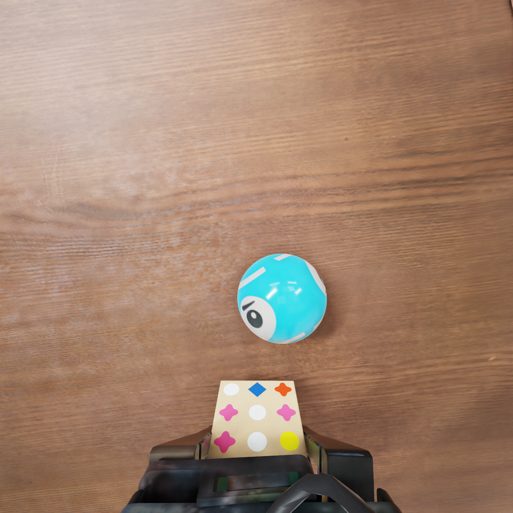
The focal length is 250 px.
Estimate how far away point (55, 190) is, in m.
0.18
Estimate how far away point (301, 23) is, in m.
0.15
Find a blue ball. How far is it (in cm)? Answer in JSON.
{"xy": [267, 302], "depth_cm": 13.9}
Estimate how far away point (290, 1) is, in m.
0.15
